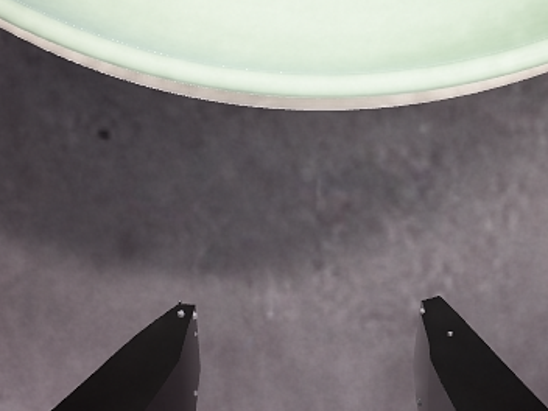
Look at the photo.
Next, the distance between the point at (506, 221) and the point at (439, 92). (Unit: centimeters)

About 6.3 cm.

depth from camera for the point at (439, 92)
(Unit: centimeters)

Looks like 13.2 cm.

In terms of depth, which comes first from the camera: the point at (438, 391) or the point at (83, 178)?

The point at (438, 391) is closer to the camera.

